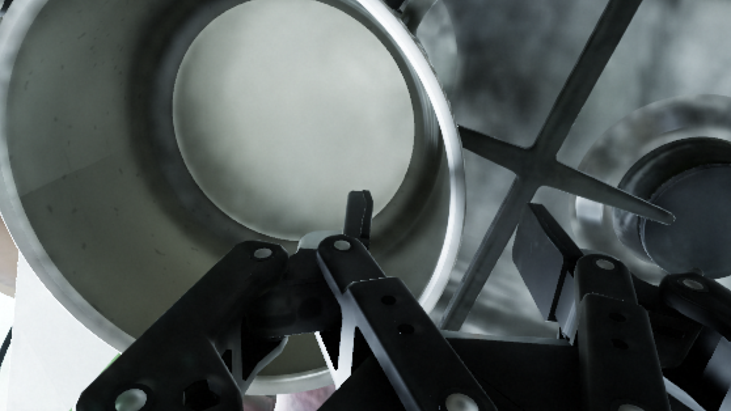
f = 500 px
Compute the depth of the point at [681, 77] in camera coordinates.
Around 0.300 m
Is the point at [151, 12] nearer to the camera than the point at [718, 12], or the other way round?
The point at [151, 12]
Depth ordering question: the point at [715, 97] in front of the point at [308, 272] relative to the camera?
No
